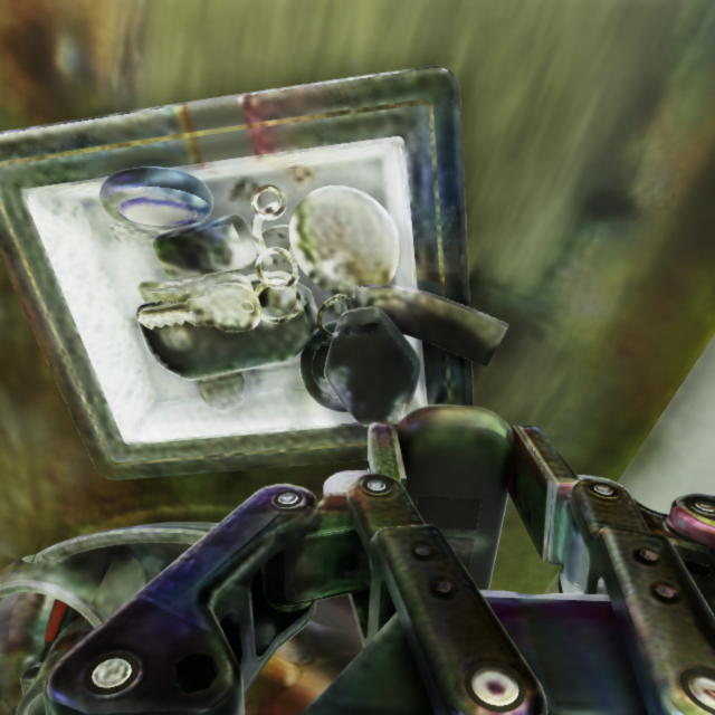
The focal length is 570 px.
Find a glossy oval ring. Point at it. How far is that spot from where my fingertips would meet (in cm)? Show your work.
Where the fingertips would meet: at (450, 454), depth ≈ 16.8 cm
Glossy oval ring: at (162, 199), depth ≈ 18.6 cm
Ahead = object depth − fingertip depth = 18.6 − 16.8 = 1.8 cm
Right of the fingertips ≈ -9.1 cm
Down from the fingertips ≈ -8.0 cm
Straight-line distance = √(ahead² + right² + down²) = √(1.8² + (-9.1)² + (-8.0)²) = 12.2 cm
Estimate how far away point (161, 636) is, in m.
0.077
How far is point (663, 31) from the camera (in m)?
0.182
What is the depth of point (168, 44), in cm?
19.1
